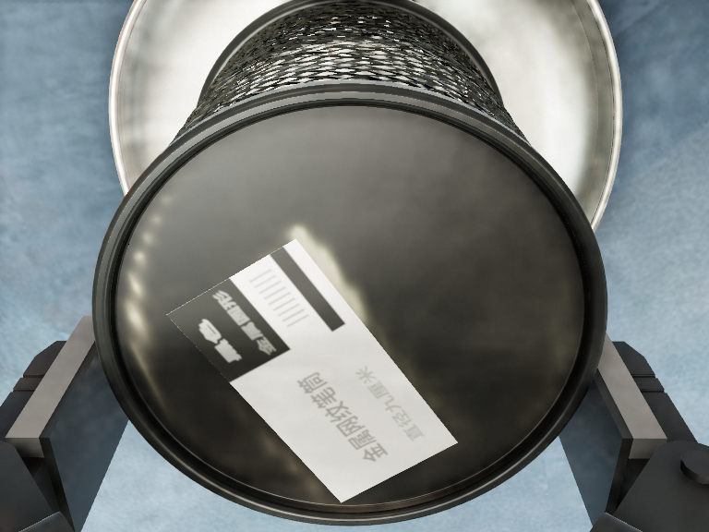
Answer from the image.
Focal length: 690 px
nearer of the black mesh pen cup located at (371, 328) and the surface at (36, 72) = black mesh pen cup located at (371, 328)
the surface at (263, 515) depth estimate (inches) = 10.4
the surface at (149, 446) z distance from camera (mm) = 249
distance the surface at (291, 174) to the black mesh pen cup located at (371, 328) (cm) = 2.9
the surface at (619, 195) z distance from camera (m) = 0.206
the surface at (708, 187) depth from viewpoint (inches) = 8.1
